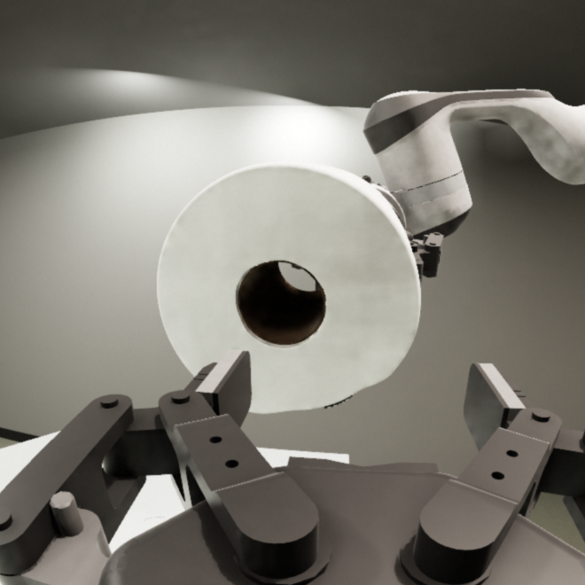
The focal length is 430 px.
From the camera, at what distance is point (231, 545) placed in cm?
5.9

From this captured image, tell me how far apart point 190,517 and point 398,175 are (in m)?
0.47

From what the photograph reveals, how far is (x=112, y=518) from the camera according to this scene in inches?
3.41

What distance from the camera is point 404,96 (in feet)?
1.46

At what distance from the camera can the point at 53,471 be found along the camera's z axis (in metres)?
0.07

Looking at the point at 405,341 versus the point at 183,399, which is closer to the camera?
the point at 183,399

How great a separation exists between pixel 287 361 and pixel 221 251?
67 mm

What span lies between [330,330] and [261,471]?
0.495 ft

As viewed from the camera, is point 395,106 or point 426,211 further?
point 426,211

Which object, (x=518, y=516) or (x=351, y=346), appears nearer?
(x=518, y=516)

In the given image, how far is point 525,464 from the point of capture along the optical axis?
0.221 ft

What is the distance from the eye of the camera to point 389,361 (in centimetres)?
21.7

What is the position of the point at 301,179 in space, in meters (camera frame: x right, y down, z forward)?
(0.004, -0.053, 0.198)

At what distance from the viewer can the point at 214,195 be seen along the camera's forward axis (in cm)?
20.8

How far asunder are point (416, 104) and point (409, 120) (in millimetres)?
22

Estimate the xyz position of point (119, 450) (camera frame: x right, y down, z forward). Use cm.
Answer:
(-4.5, 3.9, 10.0)

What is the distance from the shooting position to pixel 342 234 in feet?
0.66
